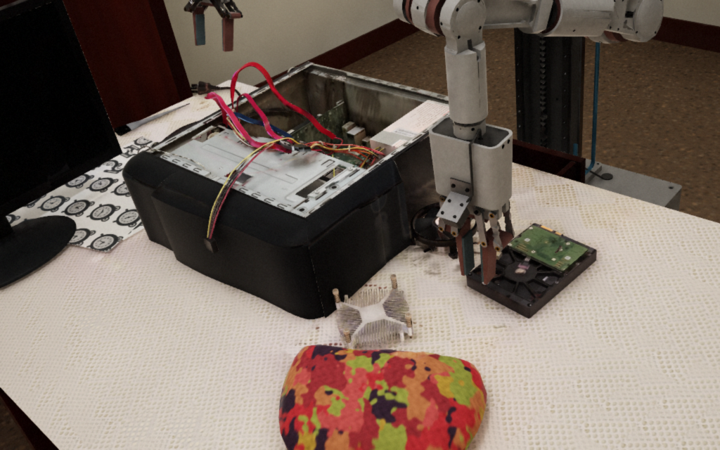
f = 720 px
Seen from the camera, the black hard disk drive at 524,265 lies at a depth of 36.6 inches.
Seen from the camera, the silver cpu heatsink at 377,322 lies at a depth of 34.7 inches.
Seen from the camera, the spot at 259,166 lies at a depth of 40.4 inches.
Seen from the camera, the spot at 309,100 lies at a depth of 51.6 inches.
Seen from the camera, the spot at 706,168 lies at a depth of 95.3 inches.
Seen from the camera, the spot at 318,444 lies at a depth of 28.8 inches.
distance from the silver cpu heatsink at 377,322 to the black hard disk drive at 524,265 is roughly 8.1 inches
